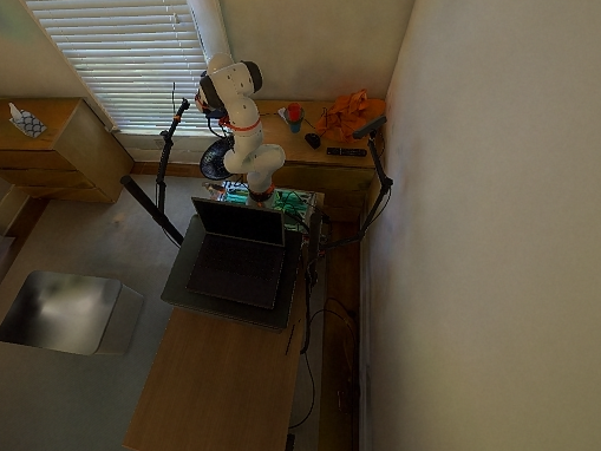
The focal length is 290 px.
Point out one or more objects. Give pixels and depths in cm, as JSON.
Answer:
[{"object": "box lid", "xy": [72, 311], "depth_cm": 164.1}, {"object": "lowest chest drawer", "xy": [86, 193], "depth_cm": 217.4}, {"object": "laptop", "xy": [236, 259], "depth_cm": 118.2}, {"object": "tissue box", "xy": [26, 128], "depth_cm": 161.1}, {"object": "orange towel", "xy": [339, 115], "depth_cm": 166.1}]

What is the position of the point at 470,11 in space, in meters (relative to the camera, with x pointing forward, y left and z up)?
(0.782, -0.443, 0.583)

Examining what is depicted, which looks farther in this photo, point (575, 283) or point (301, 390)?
point (301, 390)

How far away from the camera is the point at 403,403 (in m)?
1.169

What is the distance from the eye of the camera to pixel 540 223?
53.1 centimetres

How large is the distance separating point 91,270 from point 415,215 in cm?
227.3

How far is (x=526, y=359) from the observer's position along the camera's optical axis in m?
0.560

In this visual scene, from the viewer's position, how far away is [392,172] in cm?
151.5

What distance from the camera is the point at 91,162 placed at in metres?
2.013

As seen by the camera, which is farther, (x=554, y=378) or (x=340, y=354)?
(x=340, y=354)

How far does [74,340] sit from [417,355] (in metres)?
1.738

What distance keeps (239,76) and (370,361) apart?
5.242 feet

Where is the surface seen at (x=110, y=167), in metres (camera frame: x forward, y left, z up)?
(2.223, 1.613, 0.502)

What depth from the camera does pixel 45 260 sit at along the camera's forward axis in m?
2.129

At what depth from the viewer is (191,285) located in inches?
44.62

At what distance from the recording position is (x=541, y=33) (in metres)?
0.531

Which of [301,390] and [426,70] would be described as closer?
[426,70]

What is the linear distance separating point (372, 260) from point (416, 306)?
0.795m
